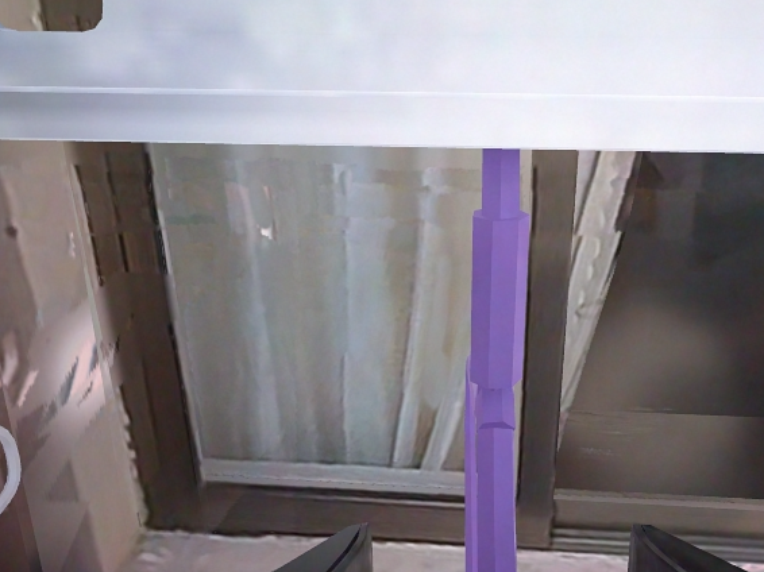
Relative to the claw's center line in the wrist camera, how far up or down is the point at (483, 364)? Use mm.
30 up
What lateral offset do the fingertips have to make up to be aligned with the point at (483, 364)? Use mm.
2 to the left
